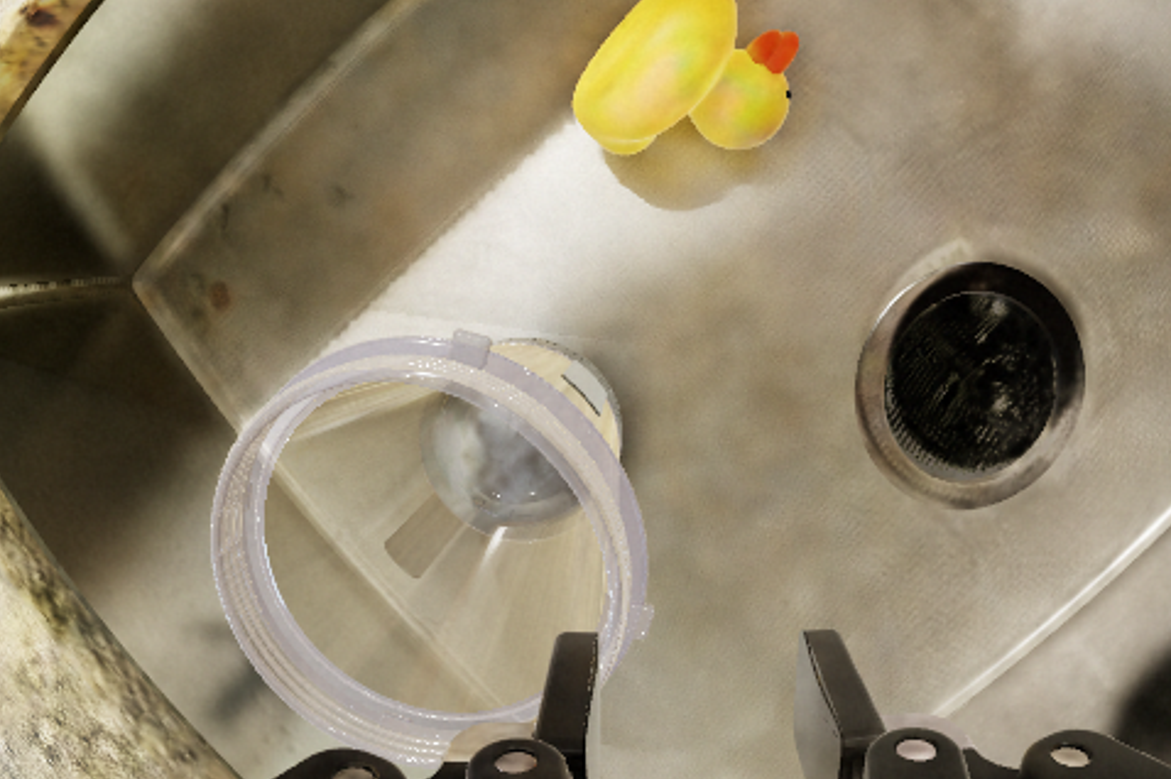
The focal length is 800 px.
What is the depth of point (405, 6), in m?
0.295
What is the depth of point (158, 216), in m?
0.286
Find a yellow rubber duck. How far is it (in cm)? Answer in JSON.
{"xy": [625, 74], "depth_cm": 24.6}
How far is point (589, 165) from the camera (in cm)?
30.4
